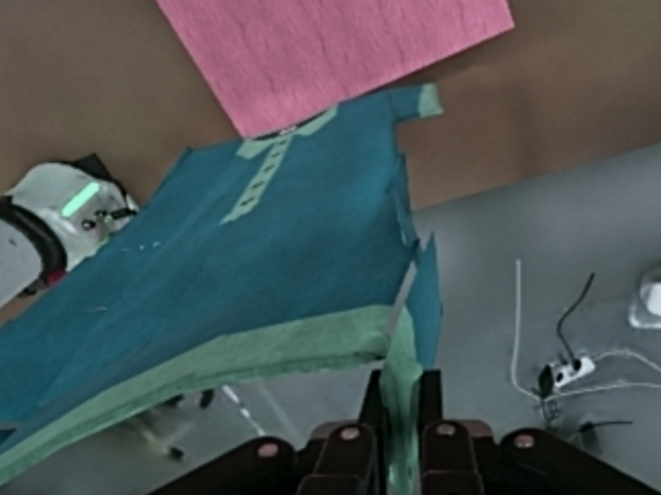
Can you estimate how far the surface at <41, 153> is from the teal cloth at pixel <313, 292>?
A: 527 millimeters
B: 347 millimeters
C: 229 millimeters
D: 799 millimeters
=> D
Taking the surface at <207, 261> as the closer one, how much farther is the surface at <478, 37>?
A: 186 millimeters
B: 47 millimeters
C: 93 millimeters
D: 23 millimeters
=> A
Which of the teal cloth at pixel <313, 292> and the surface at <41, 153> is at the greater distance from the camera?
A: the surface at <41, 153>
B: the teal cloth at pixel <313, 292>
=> A
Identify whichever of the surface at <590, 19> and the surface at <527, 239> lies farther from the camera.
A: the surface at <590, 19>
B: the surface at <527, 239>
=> B
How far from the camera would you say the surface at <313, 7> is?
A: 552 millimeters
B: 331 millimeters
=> A
